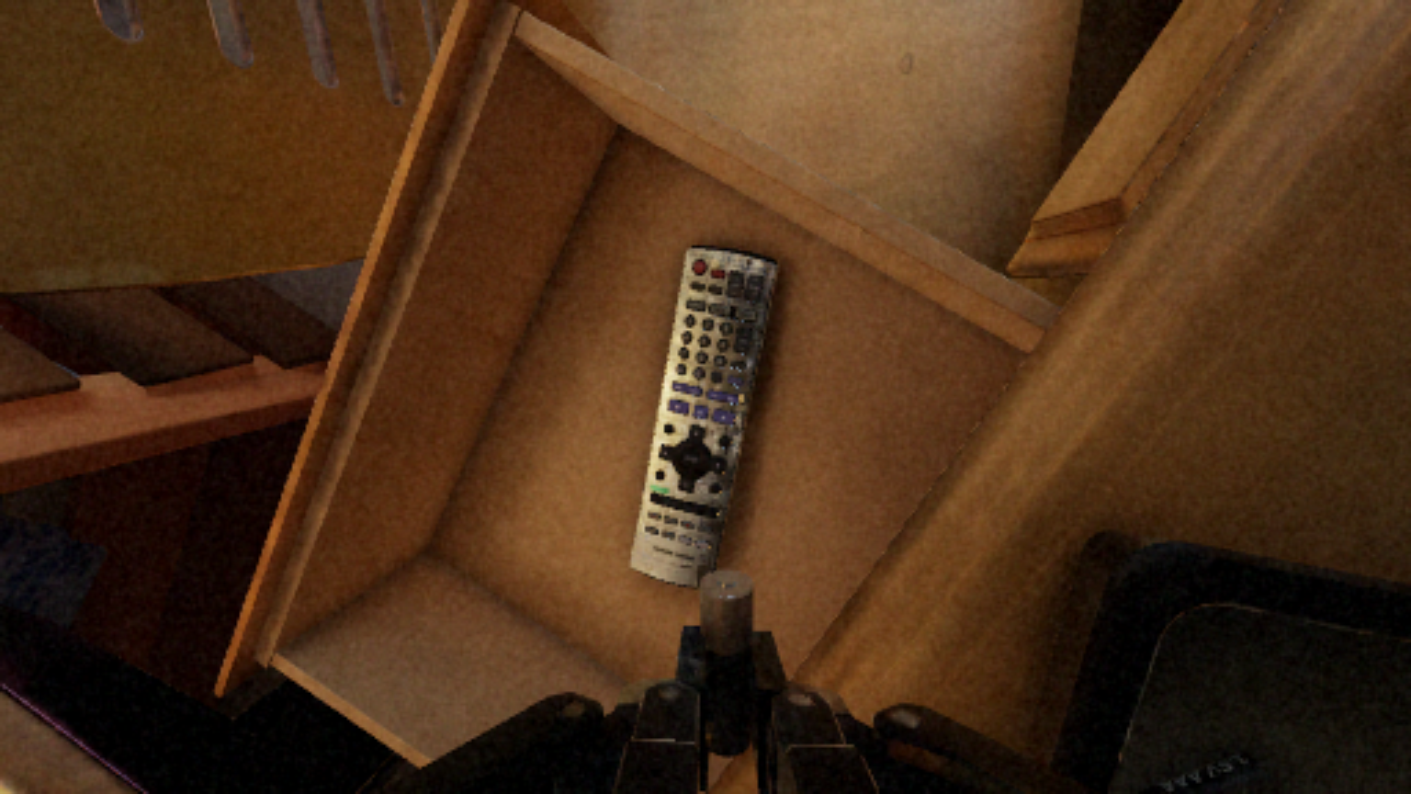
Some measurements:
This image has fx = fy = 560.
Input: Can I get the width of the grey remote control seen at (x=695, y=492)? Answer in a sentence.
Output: I'd put it at 51 millimeters.
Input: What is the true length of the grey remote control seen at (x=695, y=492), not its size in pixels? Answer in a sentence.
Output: It measures roughly 193 millimeters.
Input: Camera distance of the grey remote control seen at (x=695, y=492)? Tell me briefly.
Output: Around 318 millimeters.
